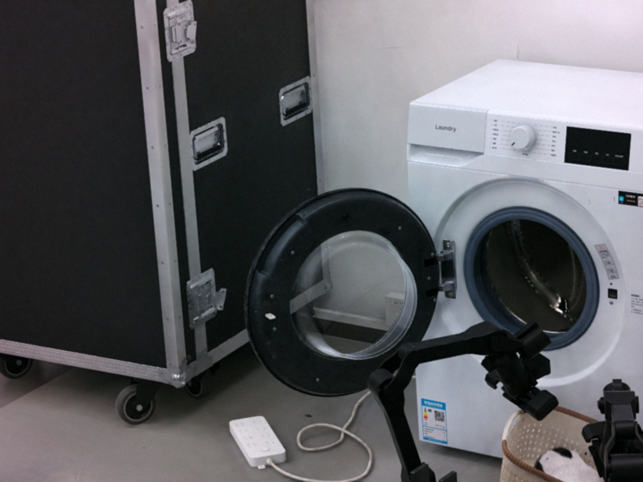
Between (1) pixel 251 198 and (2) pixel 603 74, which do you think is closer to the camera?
(2) pixel 603 74

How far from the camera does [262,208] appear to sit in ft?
17.08

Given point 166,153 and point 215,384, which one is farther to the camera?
point 215,384

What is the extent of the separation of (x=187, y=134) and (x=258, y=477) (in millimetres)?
829

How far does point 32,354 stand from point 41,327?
0.09m

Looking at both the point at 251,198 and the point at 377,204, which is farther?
the point at 251,198

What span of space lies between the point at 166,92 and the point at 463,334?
3.184 feet

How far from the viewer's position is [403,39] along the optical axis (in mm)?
5177

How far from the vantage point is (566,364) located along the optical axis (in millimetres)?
4573

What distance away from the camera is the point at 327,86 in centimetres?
535.4

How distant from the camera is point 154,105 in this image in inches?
186.95

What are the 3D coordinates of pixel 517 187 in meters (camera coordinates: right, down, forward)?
(0.429, -0.118, 4.501)

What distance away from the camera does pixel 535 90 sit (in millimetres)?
4631

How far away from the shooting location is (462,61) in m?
5.10

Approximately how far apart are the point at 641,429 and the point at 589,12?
110.3 centimetres

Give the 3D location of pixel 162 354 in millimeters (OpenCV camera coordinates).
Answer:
(-385, 275, 4975)

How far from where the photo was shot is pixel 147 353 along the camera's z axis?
16.397ft
